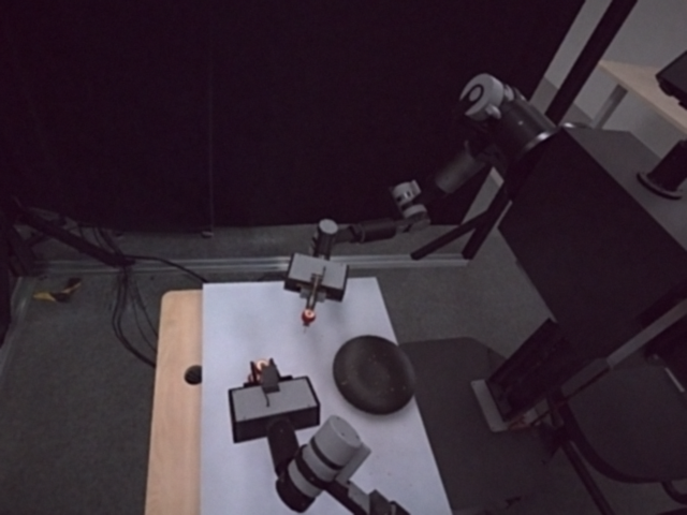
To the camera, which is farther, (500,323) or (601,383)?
(500,323)

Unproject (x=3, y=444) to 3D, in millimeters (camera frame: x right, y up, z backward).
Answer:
(-1067, -588, -1299)

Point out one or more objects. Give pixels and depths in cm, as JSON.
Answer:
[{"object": "black round plate", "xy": [359, 365], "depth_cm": 102.9}]

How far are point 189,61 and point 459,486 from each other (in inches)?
62.85

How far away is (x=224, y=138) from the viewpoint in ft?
5.697

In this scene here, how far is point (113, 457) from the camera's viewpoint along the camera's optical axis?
1335mm

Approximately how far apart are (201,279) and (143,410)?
0.579 meters

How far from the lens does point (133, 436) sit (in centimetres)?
138.8

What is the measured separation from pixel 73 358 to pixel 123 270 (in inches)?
15.83

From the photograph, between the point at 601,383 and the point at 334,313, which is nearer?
the point at 334,313

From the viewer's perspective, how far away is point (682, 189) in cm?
64.3

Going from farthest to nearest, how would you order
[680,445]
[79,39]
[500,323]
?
1. [500,323]
2. [79,39]
3. [680,445]

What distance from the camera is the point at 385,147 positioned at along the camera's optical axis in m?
1.956

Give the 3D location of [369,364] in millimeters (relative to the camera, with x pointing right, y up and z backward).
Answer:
(66, -268, -1037)

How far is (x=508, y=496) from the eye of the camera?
3.876 feet

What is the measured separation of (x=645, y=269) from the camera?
59.9cm

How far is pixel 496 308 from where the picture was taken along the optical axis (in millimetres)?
2118

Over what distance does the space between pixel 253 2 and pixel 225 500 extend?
4.807ft
